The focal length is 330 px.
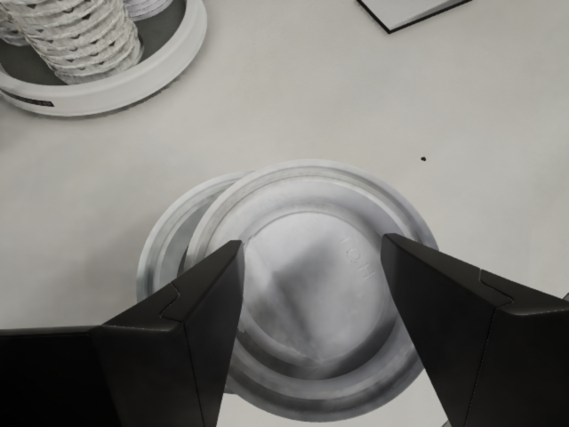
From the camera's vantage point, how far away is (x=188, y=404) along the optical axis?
0.202 ft

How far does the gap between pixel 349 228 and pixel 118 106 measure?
27.2 centimetres

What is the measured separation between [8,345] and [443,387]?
0.275 ft

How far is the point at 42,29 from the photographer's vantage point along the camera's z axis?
0.262 metres

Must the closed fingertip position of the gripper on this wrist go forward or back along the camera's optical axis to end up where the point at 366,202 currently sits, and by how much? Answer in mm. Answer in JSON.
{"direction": "forward", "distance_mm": 23}

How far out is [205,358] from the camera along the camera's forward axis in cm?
7.0

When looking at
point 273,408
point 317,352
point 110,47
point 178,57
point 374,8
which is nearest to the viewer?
point 273,408

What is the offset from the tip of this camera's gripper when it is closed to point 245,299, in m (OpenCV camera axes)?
(-0.024, 0.018, 0.009)

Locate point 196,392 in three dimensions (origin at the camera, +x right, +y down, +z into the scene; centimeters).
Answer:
(-1.7, 3.6, 6.6)

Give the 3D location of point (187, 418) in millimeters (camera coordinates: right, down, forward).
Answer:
(-18, 38, 61)

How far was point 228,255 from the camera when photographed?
9.2 centimetres

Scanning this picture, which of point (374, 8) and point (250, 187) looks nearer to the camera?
point (250, 187)

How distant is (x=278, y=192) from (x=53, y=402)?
0.107 m

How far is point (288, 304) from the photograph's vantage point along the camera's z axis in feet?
0.416

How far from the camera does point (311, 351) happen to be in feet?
0.389

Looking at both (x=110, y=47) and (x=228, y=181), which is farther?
(x=110, y=47)

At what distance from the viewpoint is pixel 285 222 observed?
141 mm

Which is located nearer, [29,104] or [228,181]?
[228,181]

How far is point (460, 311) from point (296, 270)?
0.235 ft

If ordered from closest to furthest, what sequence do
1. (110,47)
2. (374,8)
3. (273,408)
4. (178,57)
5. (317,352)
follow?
(273,408), (317,352), (110,47), (178,57), (374,8)

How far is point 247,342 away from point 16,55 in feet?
1.265

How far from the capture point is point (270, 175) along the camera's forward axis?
0.449 feet

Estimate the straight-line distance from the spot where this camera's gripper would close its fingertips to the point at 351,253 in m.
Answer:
0.030

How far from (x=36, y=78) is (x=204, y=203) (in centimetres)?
28.6

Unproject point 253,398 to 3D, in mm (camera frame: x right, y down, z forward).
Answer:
(-9, 57, 101)

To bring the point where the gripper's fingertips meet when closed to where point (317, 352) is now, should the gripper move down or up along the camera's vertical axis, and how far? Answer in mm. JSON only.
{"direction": "down", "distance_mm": 38}

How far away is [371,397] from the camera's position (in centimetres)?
10.5
